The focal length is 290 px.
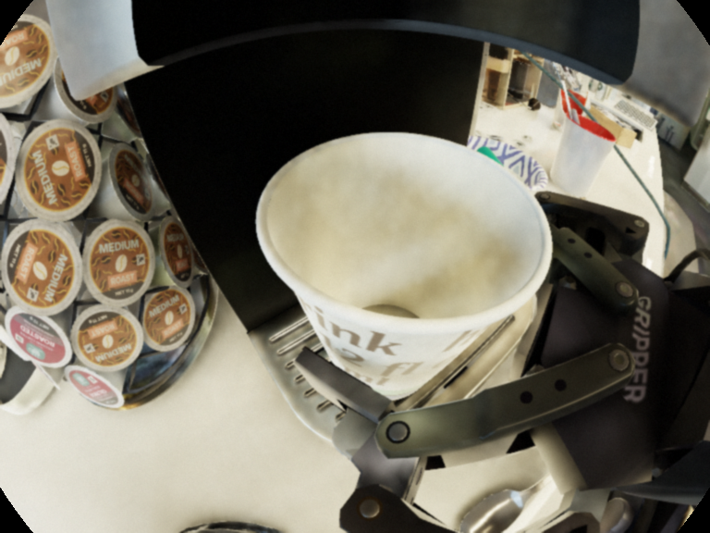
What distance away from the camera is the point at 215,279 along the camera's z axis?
0.456 ft

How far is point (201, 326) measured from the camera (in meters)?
0.210

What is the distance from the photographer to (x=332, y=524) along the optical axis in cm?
13.1

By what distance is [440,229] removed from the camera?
130mm

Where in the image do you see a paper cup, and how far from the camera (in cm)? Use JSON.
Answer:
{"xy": [383, 293], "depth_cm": 17.6}

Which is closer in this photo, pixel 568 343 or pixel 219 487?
pixel 568 343

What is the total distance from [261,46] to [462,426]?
13.3cm

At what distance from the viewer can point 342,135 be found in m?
0.132

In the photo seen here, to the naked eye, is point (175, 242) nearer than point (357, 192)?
No

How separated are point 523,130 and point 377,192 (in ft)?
1.946

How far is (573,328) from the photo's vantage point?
65 millimetres

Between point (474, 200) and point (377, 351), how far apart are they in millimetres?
74

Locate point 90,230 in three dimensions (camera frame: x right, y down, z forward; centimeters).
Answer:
(-15.3, -2.1, 11.5)

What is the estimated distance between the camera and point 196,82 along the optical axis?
76mm

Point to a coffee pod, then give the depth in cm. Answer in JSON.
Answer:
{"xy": [100, 349], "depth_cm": 12.2}

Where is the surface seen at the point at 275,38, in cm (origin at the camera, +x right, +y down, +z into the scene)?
(-3.0, -8.5, 8.1)

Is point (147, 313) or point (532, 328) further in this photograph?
point (147, 313)

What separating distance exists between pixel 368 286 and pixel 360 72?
116 millimetres

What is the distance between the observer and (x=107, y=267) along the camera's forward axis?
116 millimetres
